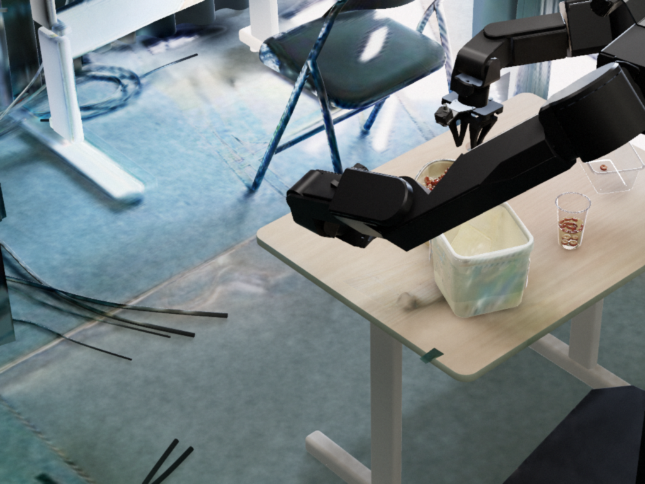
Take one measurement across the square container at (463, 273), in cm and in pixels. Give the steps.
Physical size ≈ 18.5 cm
Opposite edges: (430, 266), (525, 287)
Size in the image = √((525 − 430)² + (287 − 266)²) = 97 px
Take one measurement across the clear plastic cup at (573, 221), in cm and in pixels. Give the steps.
Physical size ≈ 11.1 cm
Opposite edges: (573, 192), (573, 249)
Size in the image = 249 − 192 = 57 px
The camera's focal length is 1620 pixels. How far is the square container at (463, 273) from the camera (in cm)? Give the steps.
Distance from the camera = focal length × physical size ÷ size in the image = 1620 × 18.5 ÷ 97 = 309.0 cm
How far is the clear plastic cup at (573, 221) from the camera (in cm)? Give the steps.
Distance from the camera = focal length × physical size ÷ size in the image = 1620 × 11.1 ÷ 57 = 315.5 cm
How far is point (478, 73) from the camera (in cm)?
297.9
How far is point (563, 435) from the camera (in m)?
3.265
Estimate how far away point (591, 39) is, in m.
2.992
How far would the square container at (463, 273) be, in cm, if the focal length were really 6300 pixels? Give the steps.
Distance from the camera = focal length × physical size ÷ size in the image = 6300 × 18.5 ÷ 97 = 1201.5 cm
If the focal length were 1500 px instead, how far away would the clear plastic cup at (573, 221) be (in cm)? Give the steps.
Distance from the camera = focal length × physical size ÷ size in the image = 1500 × 11.1 ÷ 57 = 292.1 cm
